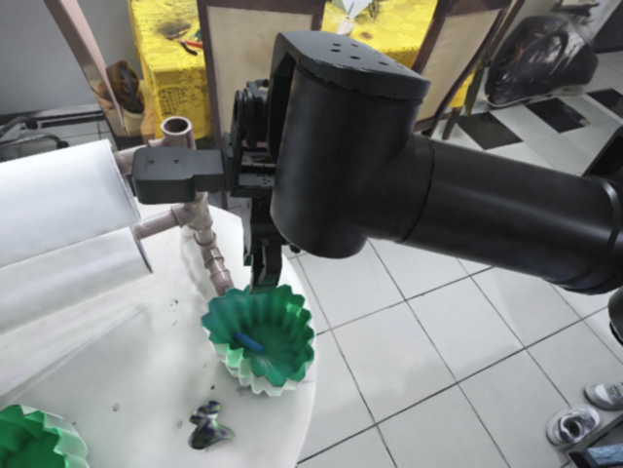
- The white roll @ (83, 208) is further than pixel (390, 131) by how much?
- 6.3 inches.
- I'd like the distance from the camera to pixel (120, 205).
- 14.2 inches.
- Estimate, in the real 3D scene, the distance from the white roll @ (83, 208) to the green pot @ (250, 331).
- 11.4 inches.
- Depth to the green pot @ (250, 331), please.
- 21.0 inches.
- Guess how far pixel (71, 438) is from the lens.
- 14.6 inches.
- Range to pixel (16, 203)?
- 12.7 inches.
